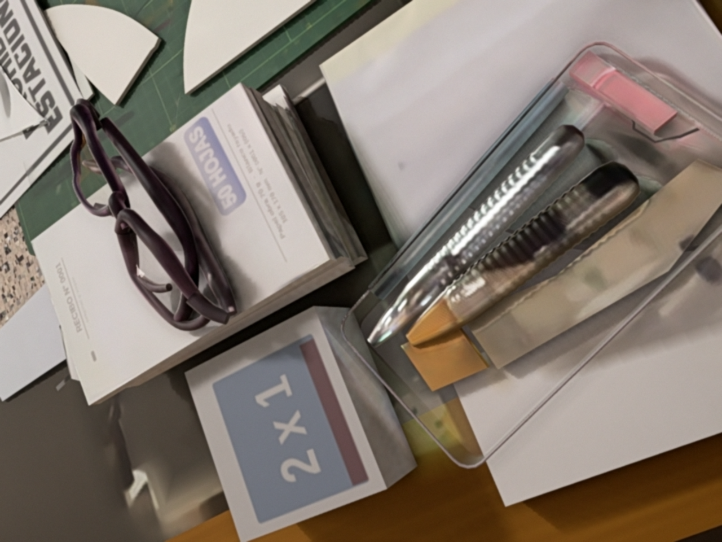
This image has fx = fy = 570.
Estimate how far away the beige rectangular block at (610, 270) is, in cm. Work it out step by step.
Physical size ≈ 2.5 cm
Edges: (592, 245), (628, 294)
Size in the image = sqrt((628 - 592)^2 + (294 - 245)^2) = 61 px
Depth = focal length * physical size / size in the image = 570 * 2.5 / 61 = 23.4 cm
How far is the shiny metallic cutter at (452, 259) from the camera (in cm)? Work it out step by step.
Physical size ≈ 13.7 cm
Edges: (371, 344), (579, 129)
Size in the image = sqrt((579 - 371)^2 + (344 - 129)^2) = 299 px
Depth = focal length * physical size / size in the image = 570 * 13.7 / 299 = 26.1 cm
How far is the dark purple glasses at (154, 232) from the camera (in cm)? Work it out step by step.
Physical size ≈ 12.8 cm
Edges: (73, 105), (211, 320)
Size in the image = sqrt((211 - 73)^2 + (320 - 105)^2) = 255 px
Depth = focal length * physical size / size in the image = 570 * 12.8 / 255 = 28.6 cm
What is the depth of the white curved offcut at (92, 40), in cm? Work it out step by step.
Physical size ≈ 4.9 cm
Edges: (76, 65), (113, 10)
Size in the image = sqrt((113 - 76)^2 + (65 - 10)^2) = 66 px
Depth = focal length * physical size / size in the image = 570 * 4.9 / 66 = 42.3 cm
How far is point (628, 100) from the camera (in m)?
0.249
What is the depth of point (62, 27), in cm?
42.9
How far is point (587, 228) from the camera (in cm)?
24.6
